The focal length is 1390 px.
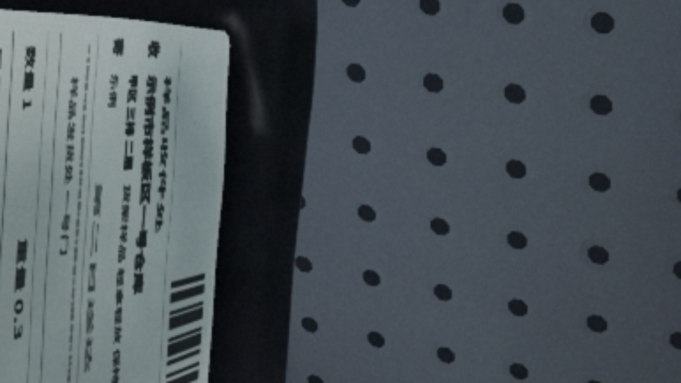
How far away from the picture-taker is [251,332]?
11.18 inches

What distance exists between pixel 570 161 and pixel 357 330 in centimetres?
10.8

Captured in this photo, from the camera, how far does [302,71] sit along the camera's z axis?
0.931 feet

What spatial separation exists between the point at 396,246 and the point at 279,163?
0.174 m

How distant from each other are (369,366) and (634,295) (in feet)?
0.339

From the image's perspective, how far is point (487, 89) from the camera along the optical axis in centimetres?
40.7

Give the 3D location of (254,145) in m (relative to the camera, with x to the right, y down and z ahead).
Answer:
(-0.017, -0.009, 0.278)

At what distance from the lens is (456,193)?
1.412ft

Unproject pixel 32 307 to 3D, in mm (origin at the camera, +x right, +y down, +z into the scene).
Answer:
(-49, 19, 220)

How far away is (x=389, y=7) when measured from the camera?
0.408 meters

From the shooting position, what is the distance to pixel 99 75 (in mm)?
229

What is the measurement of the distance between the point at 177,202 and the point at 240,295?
1.27 inches

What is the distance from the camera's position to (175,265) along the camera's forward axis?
26.0 cm

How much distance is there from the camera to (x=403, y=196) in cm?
44.0

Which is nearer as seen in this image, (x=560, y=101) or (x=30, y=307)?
(x=30, y=307)

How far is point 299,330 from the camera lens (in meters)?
0.488

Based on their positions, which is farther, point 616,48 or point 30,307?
point 616,48

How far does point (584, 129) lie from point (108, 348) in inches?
7.82

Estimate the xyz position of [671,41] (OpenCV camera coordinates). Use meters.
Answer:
(0.088, -0.040, 0.376)

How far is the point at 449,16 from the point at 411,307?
10.7cm
